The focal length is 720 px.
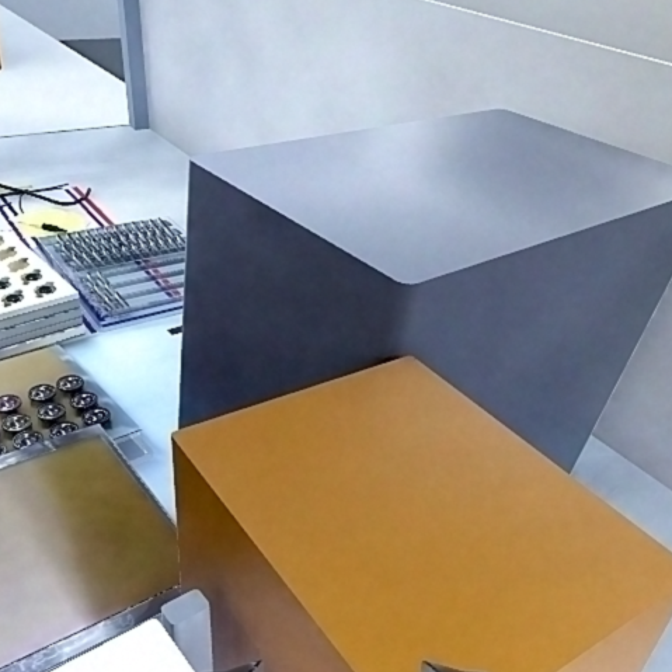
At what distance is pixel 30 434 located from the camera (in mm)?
821

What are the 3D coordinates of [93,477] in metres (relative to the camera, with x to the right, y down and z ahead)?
(-0.230, 0.136, 0.675)

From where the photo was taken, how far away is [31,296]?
41.14 inches

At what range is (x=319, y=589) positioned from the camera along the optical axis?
0.31 metres

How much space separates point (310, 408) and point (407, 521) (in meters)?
0.10

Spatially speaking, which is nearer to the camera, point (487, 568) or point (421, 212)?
point (487, 568)

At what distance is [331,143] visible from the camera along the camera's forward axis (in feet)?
2.30

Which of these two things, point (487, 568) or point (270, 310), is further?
point (270, 310)

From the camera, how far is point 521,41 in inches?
37.01

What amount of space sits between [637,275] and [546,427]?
6.87 inches

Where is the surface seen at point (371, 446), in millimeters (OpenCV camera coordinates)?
(19, 63, 398)

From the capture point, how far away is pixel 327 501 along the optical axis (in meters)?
0.36

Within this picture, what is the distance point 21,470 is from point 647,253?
0.61 m

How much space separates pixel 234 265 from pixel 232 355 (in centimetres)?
8.6

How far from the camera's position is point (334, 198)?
1.904ft

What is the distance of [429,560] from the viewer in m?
0.33

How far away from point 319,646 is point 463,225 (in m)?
0.35

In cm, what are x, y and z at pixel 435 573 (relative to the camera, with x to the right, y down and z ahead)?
(4.6, 11.0, 32.1)

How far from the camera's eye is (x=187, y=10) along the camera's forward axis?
165.9 cm

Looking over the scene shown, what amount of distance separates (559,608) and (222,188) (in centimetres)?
42.2
